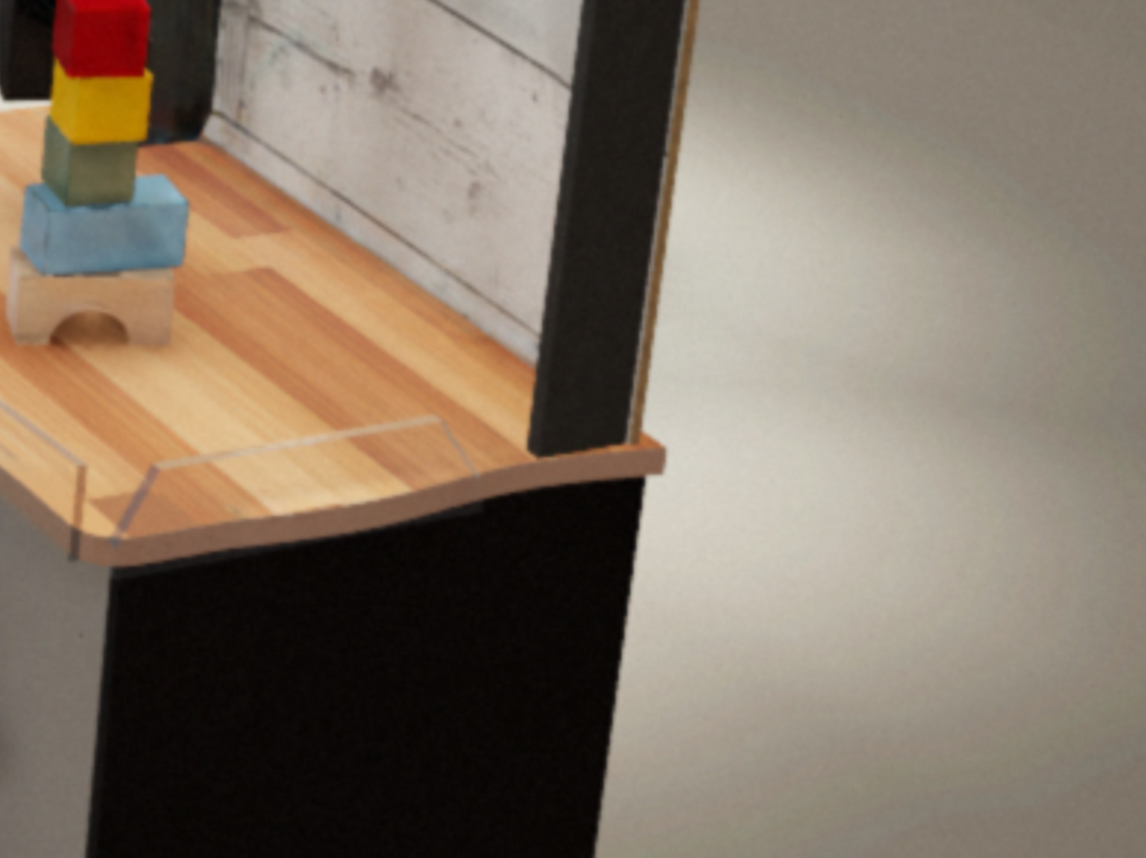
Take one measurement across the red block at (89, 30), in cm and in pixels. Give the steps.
True span ~ 3.9 cm
Edges: (53, 30), (149, 30)
Span in the image = 149 - 53 = 96 px
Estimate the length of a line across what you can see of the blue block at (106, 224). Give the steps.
True span ~ 6.6 cm
Edges: (21, 231), (187, 219)
Span in the image = sqrt((187 - 21)**2 + (231 - 219)**2) = 166 px
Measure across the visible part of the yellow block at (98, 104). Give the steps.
True span ~ 4.0 cm
Edges: (50, 100), (149, 110)
Span in the image = sqrt((149 - 50)**2 + (110 - 100)**2) = 100 px
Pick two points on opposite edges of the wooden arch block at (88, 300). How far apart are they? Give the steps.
True span ~ 6.7 cm
Edges: (6, 295), (173, 306)
Span in the image = sqrt((173 - 6)**2 + (306 - 295)**2) = 167 px
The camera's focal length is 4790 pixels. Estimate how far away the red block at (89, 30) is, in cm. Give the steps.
Depth = focal length * true span / span in the image = 4790 * 3.9 / 96 = 194.6 cm
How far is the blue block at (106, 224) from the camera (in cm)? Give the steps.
Depth = focal length * true span / span in the image = 4790 * 6.6 / 166 = 190.4 cm
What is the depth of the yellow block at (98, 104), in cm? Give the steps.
Depth = focal length * true span / span in the image = 4790 * 4.0 / 100 = 191.6 cm
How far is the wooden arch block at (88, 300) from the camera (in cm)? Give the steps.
Depth = focal length * true span / span in the image = 4790 * 6.7 / 167 = 192.2 cm
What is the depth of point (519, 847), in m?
1.917
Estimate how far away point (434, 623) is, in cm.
184.6
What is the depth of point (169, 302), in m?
1.903
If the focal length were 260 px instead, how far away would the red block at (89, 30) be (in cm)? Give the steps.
Depth = focal length * true span / span in the image = 260 * 3.9 / 96 = 10.6 cm
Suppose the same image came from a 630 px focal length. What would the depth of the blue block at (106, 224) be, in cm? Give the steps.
Depth = focal length * true span / span in the image = 630 * 6.6 / 166 = 25.0 cm
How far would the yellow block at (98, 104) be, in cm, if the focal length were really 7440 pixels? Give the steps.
Depth = focal length * true span / span in the image = 7440 * 4.0 / 100 = 297.6 cm
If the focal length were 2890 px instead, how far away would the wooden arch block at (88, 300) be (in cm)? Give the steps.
Depth = focal length * true span / span in the image = 2890 * 6.7 / 167 = 115.9 cm
